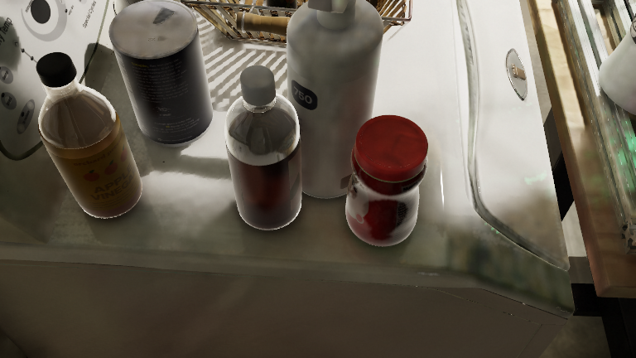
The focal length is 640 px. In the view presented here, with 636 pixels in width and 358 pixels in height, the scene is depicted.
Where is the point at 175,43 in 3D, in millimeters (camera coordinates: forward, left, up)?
(610, 137, 130)

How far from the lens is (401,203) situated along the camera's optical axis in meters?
0.580

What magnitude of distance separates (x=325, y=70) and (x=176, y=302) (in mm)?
342

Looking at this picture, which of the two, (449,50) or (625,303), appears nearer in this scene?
(449,50)

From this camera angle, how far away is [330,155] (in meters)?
0.609

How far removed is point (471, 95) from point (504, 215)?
19.7cm

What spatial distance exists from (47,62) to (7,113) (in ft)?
0.458

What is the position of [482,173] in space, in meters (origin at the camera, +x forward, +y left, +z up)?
(0.714, -0.184, 0.006)

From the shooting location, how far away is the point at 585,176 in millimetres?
863

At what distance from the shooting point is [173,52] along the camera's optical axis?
603 millimetres

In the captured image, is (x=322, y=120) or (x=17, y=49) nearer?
(x=322, y=120)

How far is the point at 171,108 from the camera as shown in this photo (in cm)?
65.8

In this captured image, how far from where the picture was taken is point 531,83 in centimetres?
87.5

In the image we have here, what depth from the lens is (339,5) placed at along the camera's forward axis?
1.568ft

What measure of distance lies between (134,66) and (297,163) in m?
0.185

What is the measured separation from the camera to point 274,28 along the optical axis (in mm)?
636

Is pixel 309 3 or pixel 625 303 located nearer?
pixel 309 3
